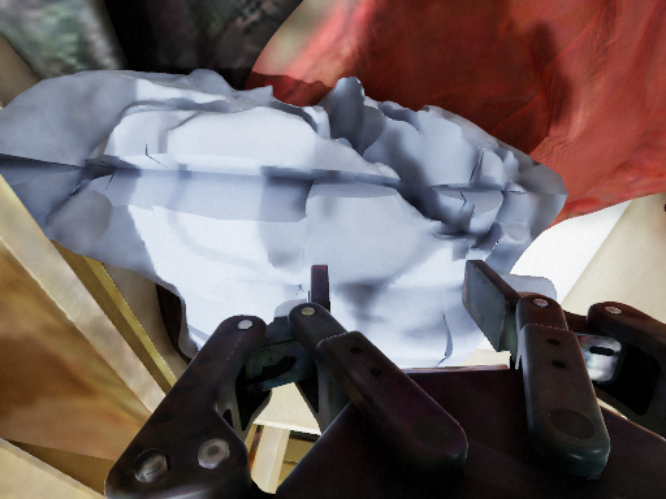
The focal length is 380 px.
Query: Where along the depth axis is the point at x=130, y=399, counting from the camera (mm)? Write numbers in words.
Result: two hundred ninety millimetres
Query: What distance separates the point at x=130, y=399 from the point at x=461, y=458 (mm)? Write numbers in words.
Result: two hundred ninety-seven millimetres
Query: Say the depth of the point at x=306, y=374. Report lengths in mm. Write numbers in words.
Result: one hundred eighteen millimetres
Query: Tell me the distance from the viewpoint to the point at x=461, y=458. Report lengths in mm. Write numbers in words.
Result: sixty-three millimetres
